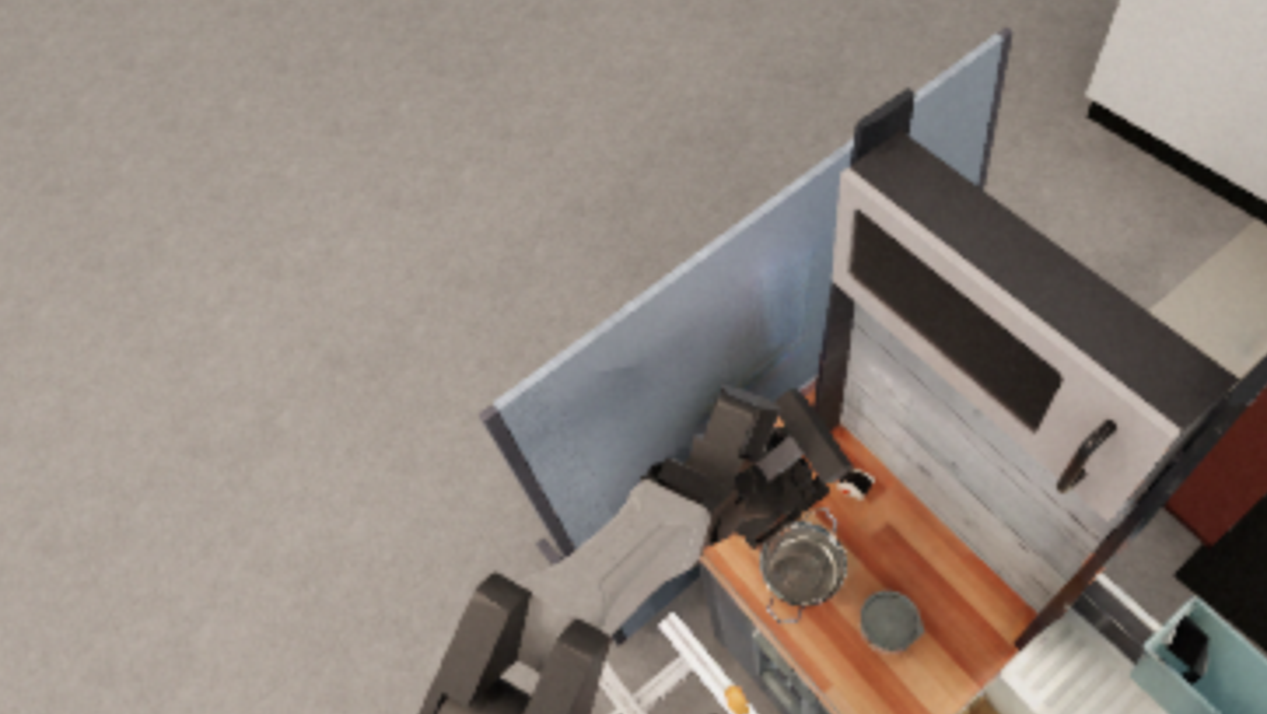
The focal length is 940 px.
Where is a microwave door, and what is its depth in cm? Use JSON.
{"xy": [1125, 446], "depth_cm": 67.1}
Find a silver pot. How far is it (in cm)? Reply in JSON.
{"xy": [785, 561], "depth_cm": 110.1}
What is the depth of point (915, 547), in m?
1.098
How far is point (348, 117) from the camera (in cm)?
232.2
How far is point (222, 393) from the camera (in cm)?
192.2
